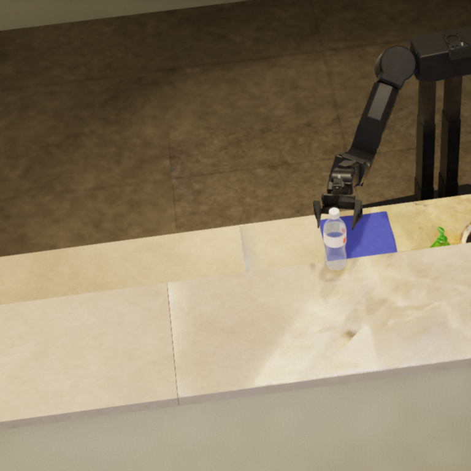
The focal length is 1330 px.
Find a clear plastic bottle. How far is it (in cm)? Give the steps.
Pixel: (336, 257)
Edges: (324, 243), (345, 243)
Size in pixels = 345 − 324 = 21 px
Real size ≈ 6.3 cm
Depth = focal length × real size ÷ size in pixels = 1330 × 6.3 ÷ 21 = 399.0 cm
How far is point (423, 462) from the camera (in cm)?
420.6
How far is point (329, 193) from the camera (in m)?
4.029
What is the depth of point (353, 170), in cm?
410.9
